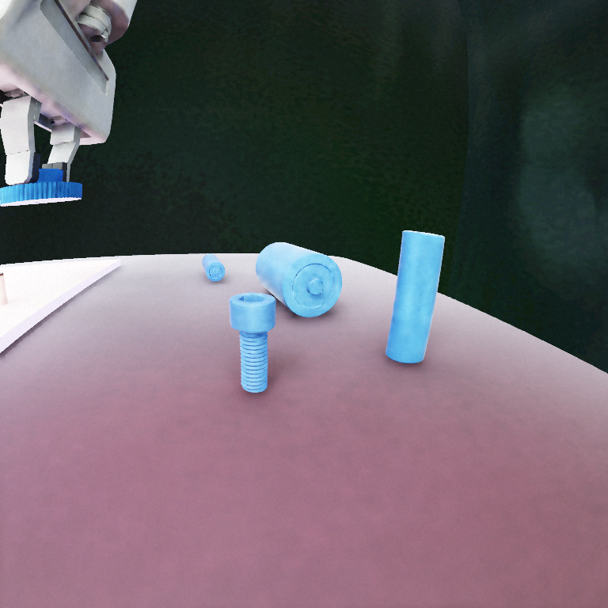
Prompt: What's the distance to the blue medium cylinder at column 419, row 277 from the camera position? Use a full sentence.
Response: The scene depth at the blue medium cylinder at column 419, row 277 is 10.0 centimeters.

Prompt: The blue thin rod at column 214, row 272 — depth? Use a full sentence.
Response: Looking through the camera, the blue thin rod at column 214, row 272 is about 21.6 centimeters away.

Prompt: please estimate depth for the white task board at column 52, row 286
Use a full sentence.
Response: The camera is separated from the white task board at column 52, row 286 by 16.1 centimeters.

Prompt: i need the depth for the blue large cylinder at column 305, row 279
Use a full sentence.
Response: The blue large cylinder at column 305, row 279 appears at a camera distance of 14.9 centimeters.

